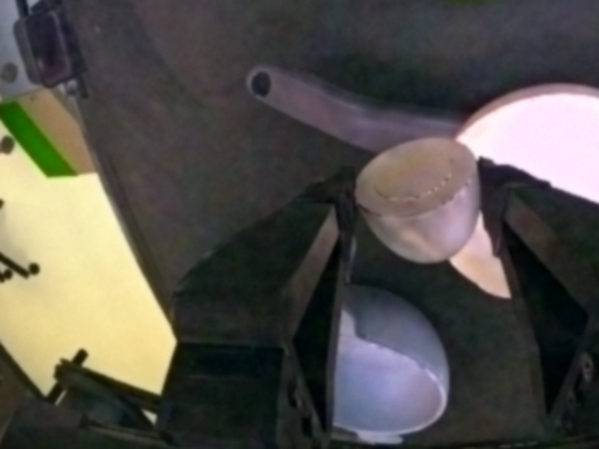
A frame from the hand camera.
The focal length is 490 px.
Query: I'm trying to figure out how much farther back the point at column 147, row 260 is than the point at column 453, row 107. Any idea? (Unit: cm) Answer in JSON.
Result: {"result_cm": 16.6}
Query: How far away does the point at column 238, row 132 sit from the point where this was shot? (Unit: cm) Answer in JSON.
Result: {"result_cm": 26.9}
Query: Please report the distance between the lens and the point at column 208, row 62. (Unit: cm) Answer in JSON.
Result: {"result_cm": 24.7}
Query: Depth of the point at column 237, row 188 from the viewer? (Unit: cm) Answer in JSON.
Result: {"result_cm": 29.6}
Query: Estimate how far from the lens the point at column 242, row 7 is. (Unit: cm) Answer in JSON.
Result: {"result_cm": 22.1}
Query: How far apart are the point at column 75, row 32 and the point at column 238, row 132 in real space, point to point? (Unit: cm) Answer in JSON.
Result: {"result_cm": 12.5}
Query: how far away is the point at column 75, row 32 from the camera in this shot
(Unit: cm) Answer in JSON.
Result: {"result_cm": 26.8}
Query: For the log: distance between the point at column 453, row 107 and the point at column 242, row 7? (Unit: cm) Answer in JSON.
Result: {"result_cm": 11.4}
